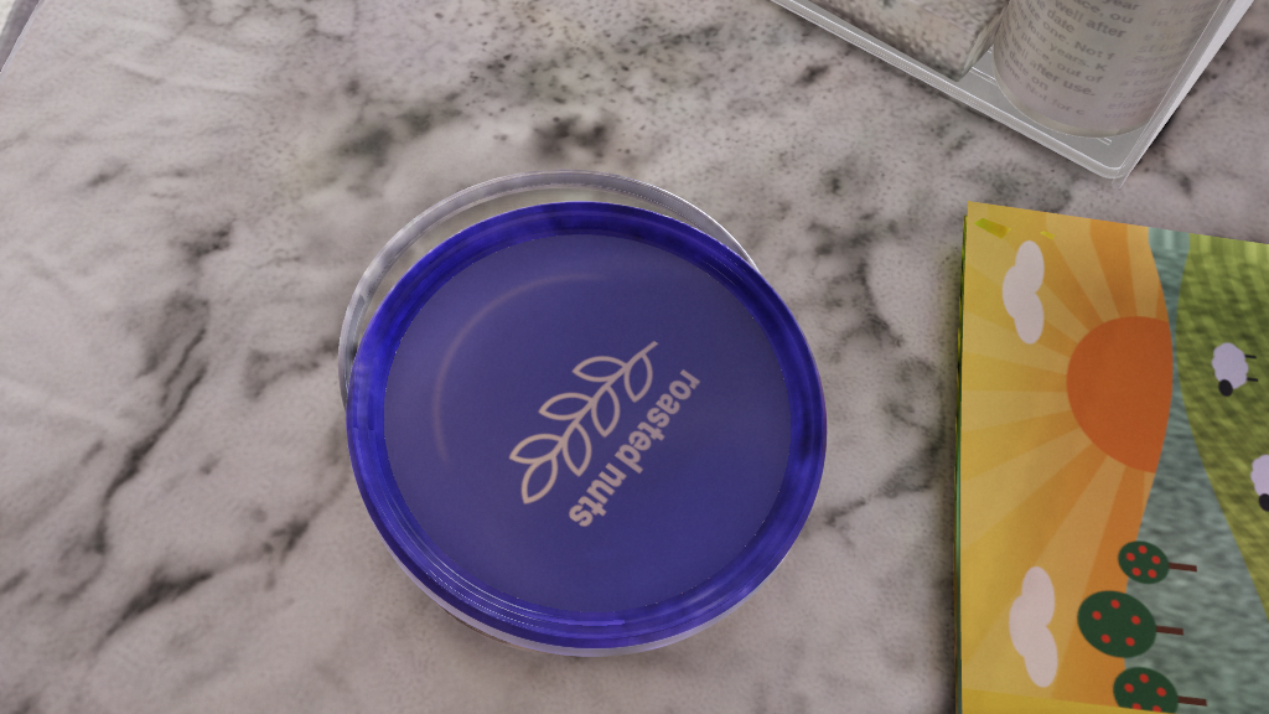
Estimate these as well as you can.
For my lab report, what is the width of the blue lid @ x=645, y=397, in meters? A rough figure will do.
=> 0.09 m
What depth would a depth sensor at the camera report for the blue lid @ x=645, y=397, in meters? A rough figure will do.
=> 0.21 m
